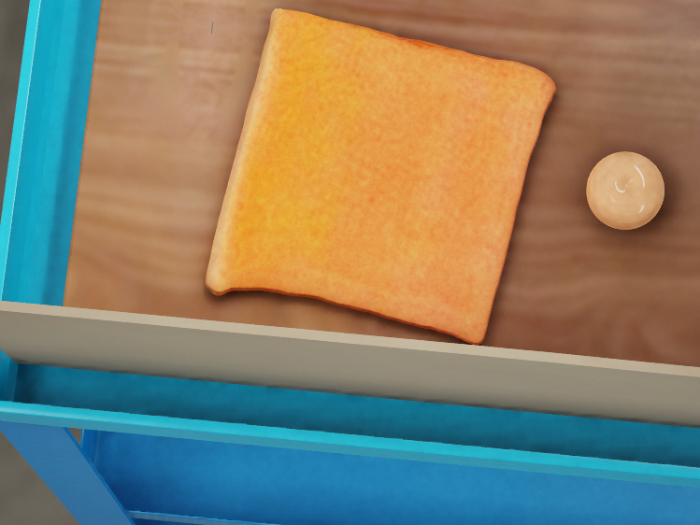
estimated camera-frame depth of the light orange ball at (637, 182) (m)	1.44
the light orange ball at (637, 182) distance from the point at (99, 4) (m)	0.32
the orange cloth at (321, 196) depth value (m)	1.46
